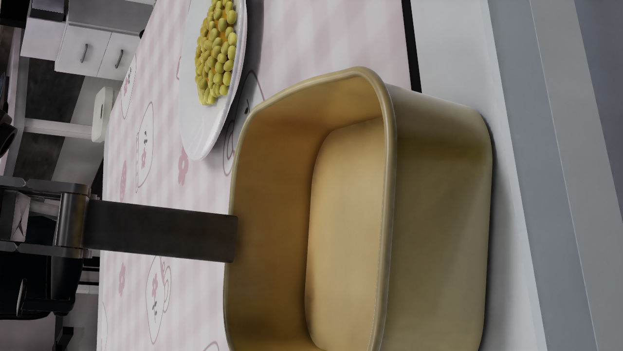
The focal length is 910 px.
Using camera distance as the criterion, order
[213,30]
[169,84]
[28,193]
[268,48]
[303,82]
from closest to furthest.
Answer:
[303,82] < [28,193] < [268,48] < [213,30] < [169,84]

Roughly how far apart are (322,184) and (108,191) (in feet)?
2.225

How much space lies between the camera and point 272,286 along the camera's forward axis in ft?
1.434

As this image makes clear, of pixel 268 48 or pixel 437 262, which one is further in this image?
pixel 268 48

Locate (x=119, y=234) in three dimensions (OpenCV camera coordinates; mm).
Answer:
(-86, 26, 405)

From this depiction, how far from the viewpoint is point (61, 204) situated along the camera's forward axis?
1.253ft

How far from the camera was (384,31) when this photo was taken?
40.2cm

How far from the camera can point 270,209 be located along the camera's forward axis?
0.440 metres

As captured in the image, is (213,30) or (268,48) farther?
(213,30)

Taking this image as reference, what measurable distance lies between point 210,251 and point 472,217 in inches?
5.96

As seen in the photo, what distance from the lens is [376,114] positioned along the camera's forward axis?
0.378 m

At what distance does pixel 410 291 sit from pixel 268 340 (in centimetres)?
14.8

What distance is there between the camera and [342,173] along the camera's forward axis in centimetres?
41.2

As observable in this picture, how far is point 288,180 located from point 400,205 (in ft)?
0.529

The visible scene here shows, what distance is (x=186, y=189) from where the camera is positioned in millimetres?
713

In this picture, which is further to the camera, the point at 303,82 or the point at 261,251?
the point at 261,251

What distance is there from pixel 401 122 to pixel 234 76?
0.286 m

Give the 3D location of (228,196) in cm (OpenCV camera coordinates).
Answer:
(-5.5, 1.4, 60.2)

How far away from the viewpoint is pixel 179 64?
78.3cm

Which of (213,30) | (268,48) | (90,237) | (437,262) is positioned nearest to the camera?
(437,262)

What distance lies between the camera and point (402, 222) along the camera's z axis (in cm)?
28.7

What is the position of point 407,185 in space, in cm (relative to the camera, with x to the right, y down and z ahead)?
(3.1, 0.3, 28.9)

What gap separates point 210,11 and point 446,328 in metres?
0.390
